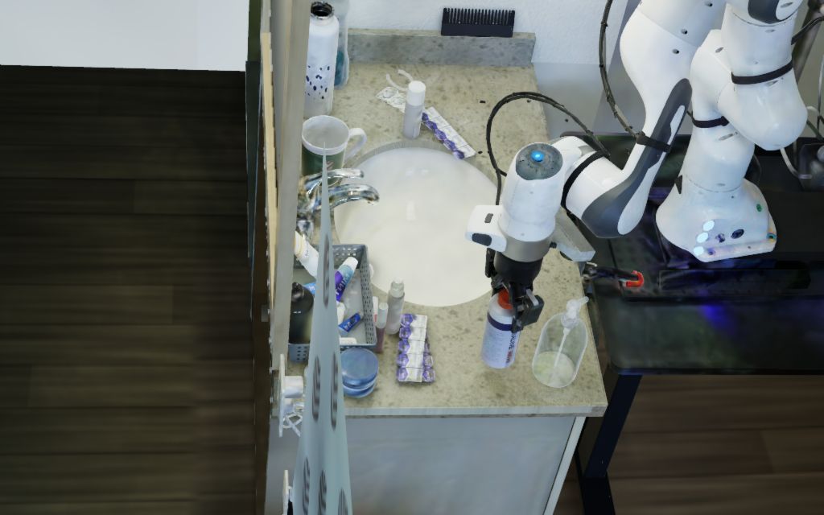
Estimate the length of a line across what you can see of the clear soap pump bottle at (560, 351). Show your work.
Physical size ≈ 7.8 cm
Edge pixels: (537, 343), (581, 358)
Size in the image = √((581 − 537)² + (358 − 343)²) = 46 px
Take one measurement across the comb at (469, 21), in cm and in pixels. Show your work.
Physical size ≈ 14.8 cm
Edge pixels: (441, 21), (514, 23)
Size in the image = √((514 − 441)² + (23 − 21)²) = 73 px
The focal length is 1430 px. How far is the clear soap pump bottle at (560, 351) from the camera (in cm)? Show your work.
Depth = focal length × physical size ÷ size in the image = 1430 × 7.8 ÷ 46 = 242.5 cm
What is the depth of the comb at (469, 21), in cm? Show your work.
Depth = focal length × physical size ÷ size in the image = 1430 × 14.8 ÷ 73 = 289.9 cm
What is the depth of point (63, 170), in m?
3.808
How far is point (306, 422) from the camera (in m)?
1.567
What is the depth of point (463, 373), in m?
2.419
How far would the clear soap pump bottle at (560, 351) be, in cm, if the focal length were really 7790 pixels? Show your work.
Depth = focal length × physical size ÷ size in the image = 7790 × 7.8 ÷ 46 = 1320.9 cm
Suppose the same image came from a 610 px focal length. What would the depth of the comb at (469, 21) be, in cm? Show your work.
Depth = focal length × physical size ÷ size in the image = 610 × 14.8 ÷ 73 = 123.7 cm
